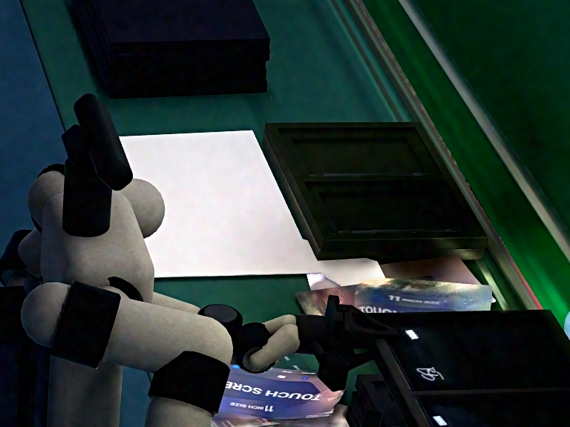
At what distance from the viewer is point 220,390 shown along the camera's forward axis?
9.978 feet

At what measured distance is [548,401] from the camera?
349.5 centimetres

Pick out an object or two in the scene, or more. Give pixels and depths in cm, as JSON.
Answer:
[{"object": "black rectangular container", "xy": [413, 417], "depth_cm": 340.3}]

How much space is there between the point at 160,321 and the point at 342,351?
563 mm

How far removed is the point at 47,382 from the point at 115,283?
191 mm

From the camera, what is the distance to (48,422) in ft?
10.554

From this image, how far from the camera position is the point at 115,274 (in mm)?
3087

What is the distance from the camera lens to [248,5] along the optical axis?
4.797m

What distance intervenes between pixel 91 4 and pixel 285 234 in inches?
29.21

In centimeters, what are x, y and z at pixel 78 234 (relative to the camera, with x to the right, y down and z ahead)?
(-25.7, 2.6, 312.7)

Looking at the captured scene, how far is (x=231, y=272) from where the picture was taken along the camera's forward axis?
4.201 metres

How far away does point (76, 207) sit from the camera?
310.8cm

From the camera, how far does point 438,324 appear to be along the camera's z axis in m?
3.619

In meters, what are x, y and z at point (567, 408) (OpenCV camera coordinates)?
(0.390, 0.269, 3.488)

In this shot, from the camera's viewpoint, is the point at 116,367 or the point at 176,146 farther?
the point at 176,146

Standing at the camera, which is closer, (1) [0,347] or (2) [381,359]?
(1) [0,347]

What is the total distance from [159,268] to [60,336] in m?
1.185

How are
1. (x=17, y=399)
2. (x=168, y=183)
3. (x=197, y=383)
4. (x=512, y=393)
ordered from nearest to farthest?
1. (x=197, y=383)
2. (x=17, y=399)
3. (x=512, y=393)
4. (x=168, y=183)
